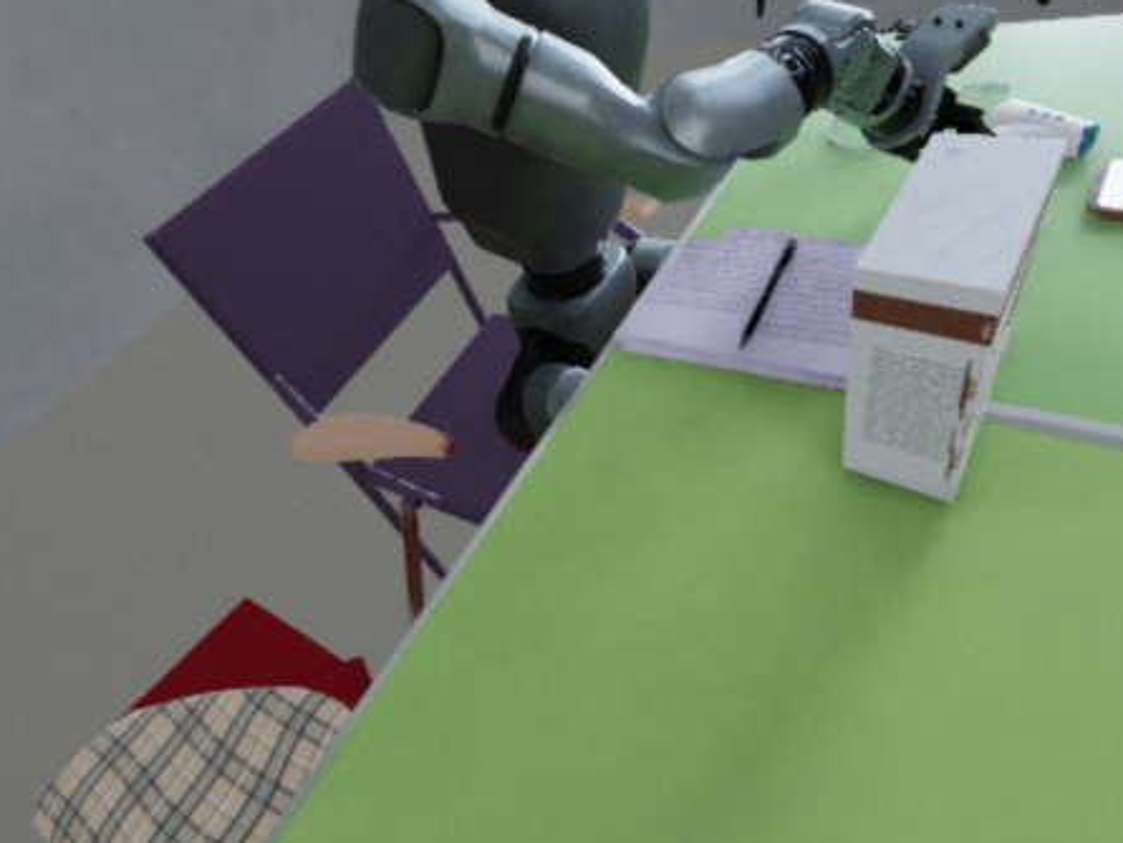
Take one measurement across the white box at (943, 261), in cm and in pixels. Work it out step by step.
Physical size: about 21.9 cm
Endpoints: (878, 478), (981, 136)
Size in pixels = sqrt((981 - 878)^2 + (478 - 136)^2) = 357 px
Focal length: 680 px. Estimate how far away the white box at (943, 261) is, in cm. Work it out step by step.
Depth = focal length * physical size / size in pixels = 680 * 21.9 / 357 = 41.7 cm
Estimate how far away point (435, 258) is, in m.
1.186
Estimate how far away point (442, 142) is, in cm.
54.7
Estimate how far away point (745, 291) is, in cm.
63.2
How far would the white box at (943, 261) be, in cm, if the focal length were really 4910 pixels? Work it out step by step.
Depth = focal length * physical size / size in pixels = 4910 * 21.9 / 357 = 301.2 cm
